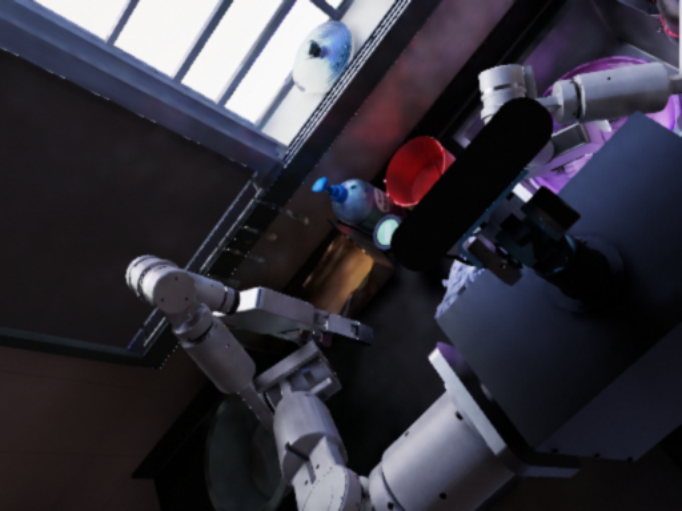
When you look at this photo, can you tell me which of the two, pixel 458,453 or pixel 232,493, is positioned farther away from the camera that took it?

pixel 232,493

Pixel 139,481 is how far from the camera? In metres, please.

1.93 meters

Which object has the greater depth, pixel 225,289 or pixel 593,7?

pixel 593,7

camera to pixel 80,308 longer than camera to pixel 628,209? True or false?

true

How distant is pixel 232,493 from pixel 80,308? In metres, please.

0.63 meters

